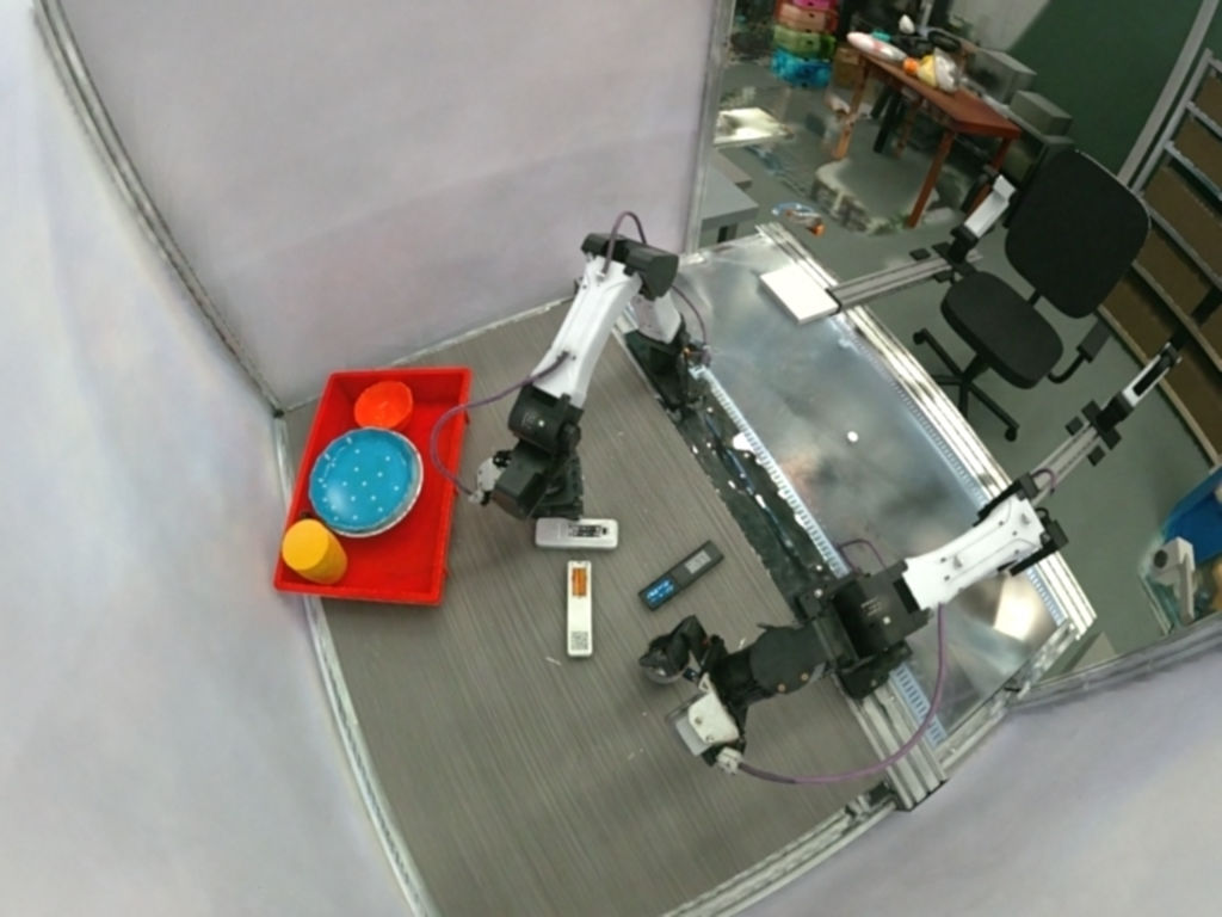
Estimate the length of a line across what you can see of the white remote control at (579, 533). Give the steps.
Physical size ≈ 13.3 cm
Edge pixels: (536, 532), (618, 534)
Size in pixels = √((618 − 536)² + (534 − 532)²) = 82 px
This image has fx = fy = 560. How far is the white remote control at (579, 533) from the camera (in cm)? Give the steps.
Depth = focal length × physical size / size in pixels = 560 × 13.3 / 82 = 90.8 cm
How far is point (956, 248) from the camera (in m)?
1.245
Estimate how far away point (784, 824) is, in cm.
68.0
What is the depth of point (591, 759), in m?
0.736
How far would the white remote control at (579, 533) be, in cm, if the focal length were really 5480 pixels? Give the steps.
Depth = focal length × physical size / size in pixels = 5480 × 13.3 / 82 = 888.8 cm
